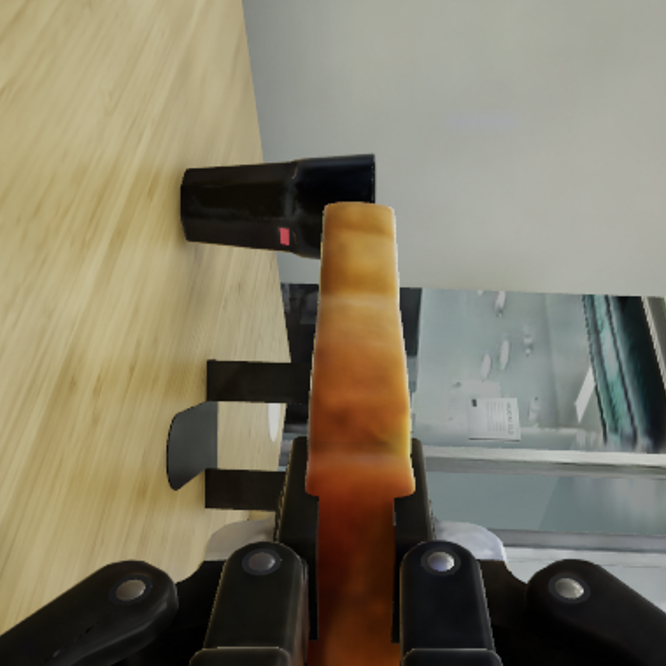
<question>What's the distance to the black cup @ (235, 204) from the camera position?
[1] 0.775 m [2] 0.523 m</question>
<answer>2</answer>
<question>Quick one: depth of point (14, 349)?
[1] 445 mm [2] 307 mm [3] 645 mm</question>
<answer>2</answer>
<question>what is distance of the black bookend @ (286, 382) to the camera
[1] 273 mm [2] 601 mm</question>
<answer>2</answer>
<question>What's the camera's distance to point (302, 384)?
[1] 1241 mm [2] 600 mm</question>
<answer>2</answer>
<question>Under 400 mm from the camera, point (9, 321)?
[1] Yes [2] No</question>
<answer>1</answer>
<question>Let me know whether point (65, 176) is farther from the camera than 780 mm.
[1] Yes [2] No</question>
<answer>2</answer>
